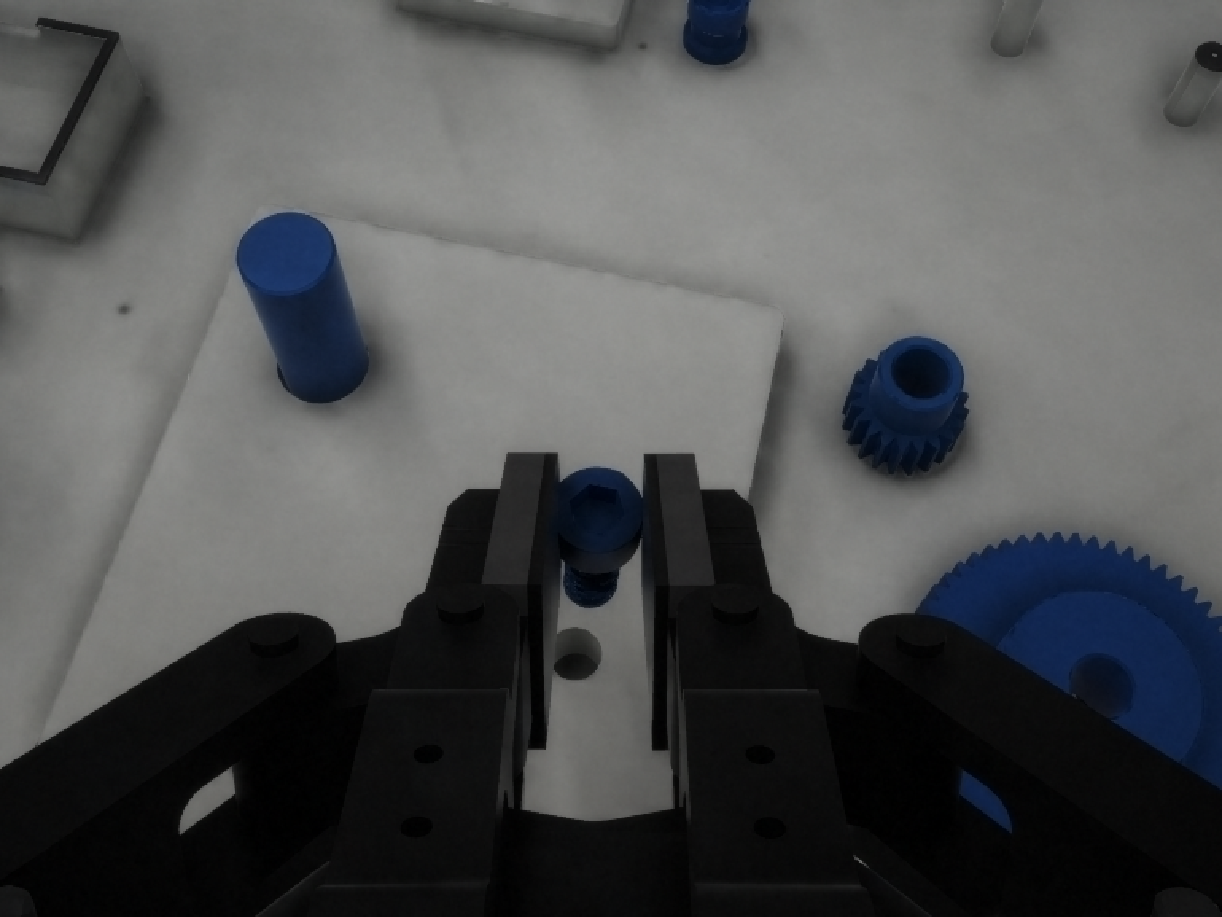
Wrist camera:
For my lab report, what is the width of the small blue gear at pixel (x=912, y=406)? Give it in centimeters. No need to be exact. 2 centimeters.
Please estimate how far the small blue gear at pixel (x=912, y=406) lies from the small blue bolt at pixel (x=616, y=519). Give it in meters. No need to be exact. 0.08 meters.
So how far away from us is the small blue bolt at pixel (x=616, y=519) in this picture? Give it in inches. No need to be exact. 7 inches.
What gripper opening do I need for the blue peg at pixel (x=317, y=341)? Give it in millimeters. 16 millimeters.
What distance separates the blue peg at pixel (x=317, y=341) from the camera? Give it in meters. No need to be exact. 0.24 meters.
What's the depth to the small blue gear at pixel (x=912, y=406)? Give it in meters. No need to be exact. 0.25 meters.
